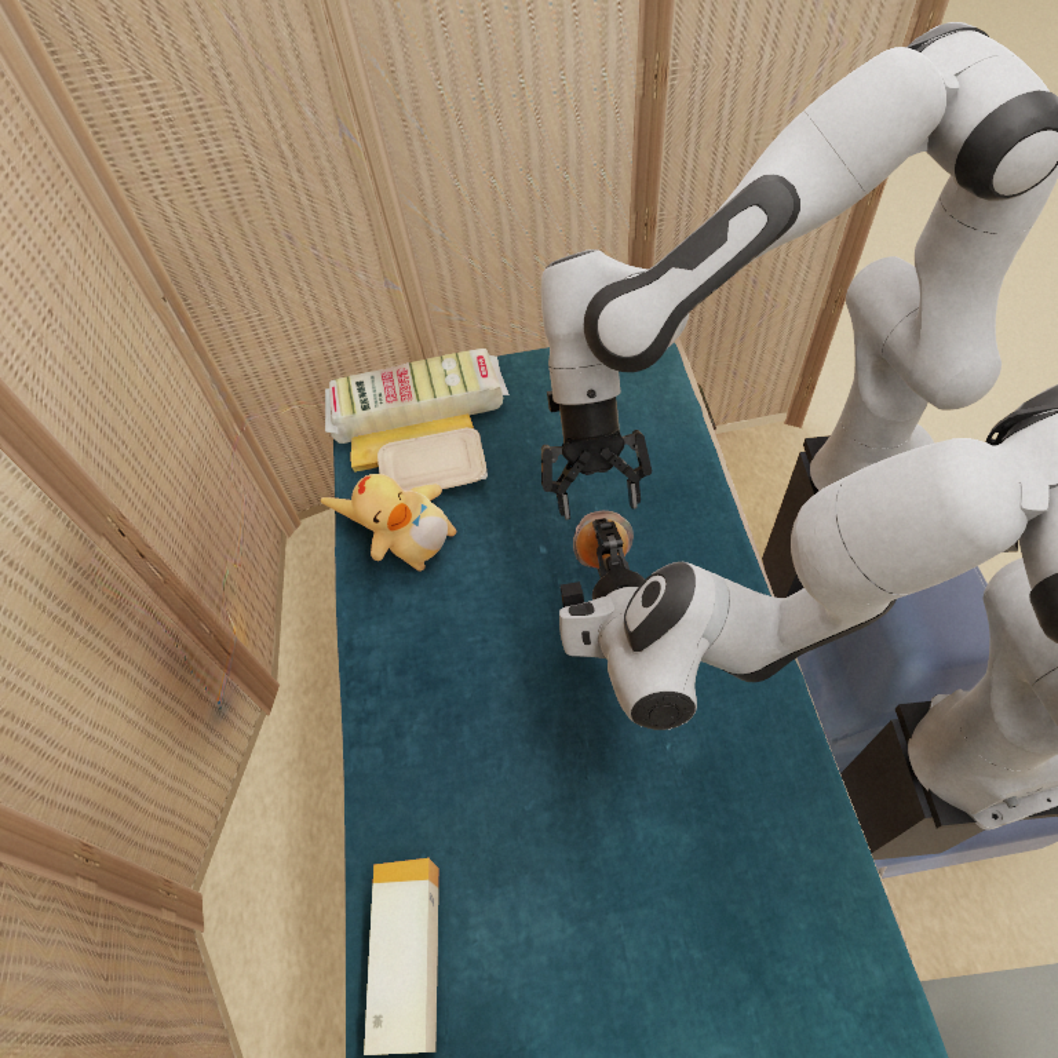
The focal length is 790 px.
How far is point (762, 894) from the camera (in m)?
1.048
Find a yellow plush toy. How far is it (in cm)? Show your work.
Pixel: (405, 522)
Edge pixels: (364, 476), (435, 553)
Apparent size = √((435 − 364)² + (553 − 476)²) = 105 px
Physical size ≈ 17.1 cm
Depth = focal length × physical size ÷ apparent size = 790 × 17.1 ÷ 105 = 128.7 cm
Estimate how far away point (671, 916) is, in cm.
104.1
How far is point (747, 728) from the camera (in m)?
1.169
